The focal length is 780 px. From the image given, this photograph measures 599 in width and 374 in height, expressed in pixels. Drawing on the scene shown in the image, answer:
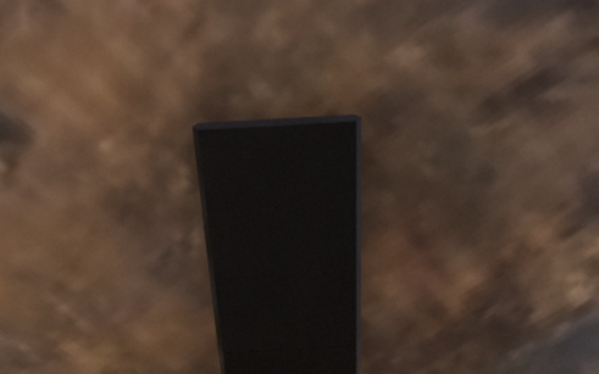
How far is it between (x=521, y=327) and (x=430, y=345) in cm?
1.4

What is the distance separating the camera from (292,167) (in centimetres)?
7.6

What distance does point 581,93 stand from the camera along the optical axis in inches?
3.84

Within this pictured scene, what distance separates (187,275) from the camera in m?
0.11

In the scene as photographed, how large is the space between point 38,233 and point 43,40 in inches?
1.06

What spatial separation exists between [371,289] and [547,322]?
0.03m

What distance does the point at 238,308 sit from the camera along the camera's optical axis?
3.32 inches

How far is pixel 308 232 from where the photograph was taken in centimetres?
8.0

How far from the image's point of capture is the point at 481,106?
97mm

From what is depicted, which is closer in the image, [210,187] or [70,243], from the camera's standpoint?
[210,187]

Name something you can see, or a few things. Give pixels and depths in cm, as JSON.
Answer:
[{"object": "black strip", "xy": [271, 342], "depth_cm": 8.7}]

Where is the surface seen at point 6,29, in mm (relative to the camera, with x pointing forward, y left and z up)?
(87, 33, 17)

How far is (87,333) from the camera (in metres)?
0.11

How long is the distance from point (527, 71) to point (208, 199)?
0.04m

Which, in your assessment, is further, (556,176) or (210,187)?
(556,176)

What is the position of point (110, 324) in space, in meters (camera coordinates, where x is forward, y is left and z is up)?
(0.111, 0.027, -0.020)

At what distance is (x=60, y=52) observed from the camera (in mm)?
89

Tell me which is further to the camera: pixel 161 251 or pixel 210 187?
pixel 161 251
